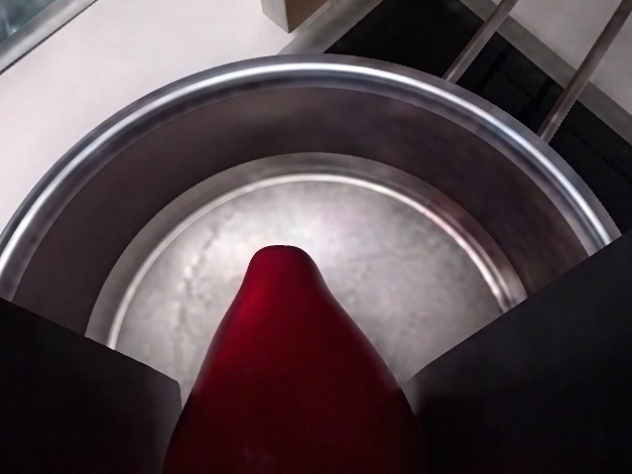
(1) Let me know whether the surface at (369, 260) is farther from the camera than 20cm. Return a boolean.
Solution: false
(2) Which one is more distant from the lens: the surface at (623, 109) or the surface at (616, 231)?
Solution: the surface at (623, 109)
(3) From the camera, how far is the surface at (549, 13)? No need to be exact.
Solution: 12cm
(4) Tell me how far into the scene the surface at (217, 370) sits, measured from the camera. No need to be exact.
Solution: 7cm
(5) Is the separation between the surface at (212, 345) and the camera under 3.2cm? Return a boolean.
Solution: false
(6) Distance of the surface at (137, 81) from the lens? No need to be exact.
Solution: 12cm
